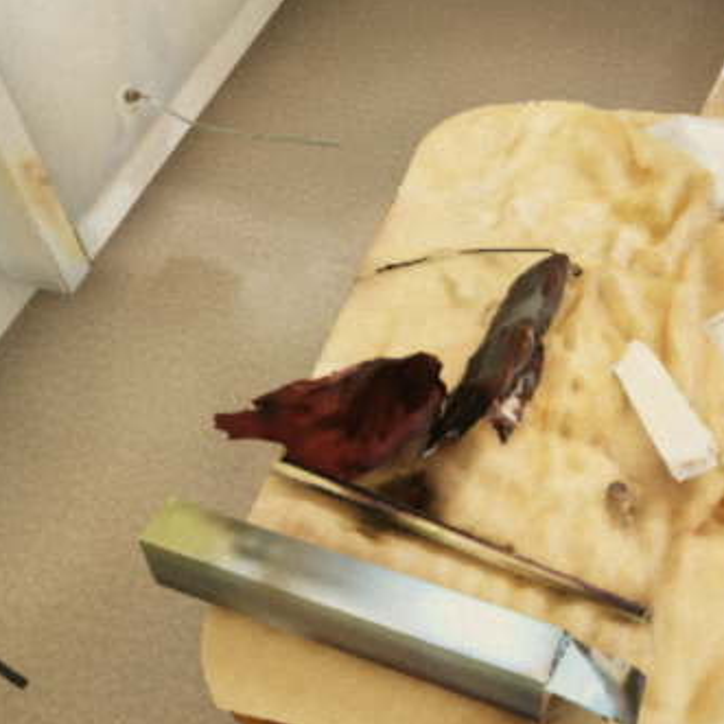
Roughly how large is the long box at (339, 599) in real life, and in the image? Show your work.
Actual size ≈ 51.1 cm
Edges: (146, 529), (640, 708)
Size in pixels = sqrt((640 - 146)^2 + (708 - 529)^2) = 525 px
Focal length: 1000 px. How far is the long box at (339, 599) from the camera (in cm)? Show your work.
Depth = focal length * actual size / size in pixels = 1000 * 51.1 / 525 = 97.3 cm
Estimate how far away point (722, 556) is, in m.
1.05
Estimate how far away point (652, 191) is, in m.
1.34
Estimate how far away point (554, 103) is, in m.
1.51
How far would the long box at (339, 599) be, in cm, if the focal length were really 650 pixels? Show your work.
Depth = focal length * actual size / size in pixels = 650 * 51.1 / 525 = 63.3 cm
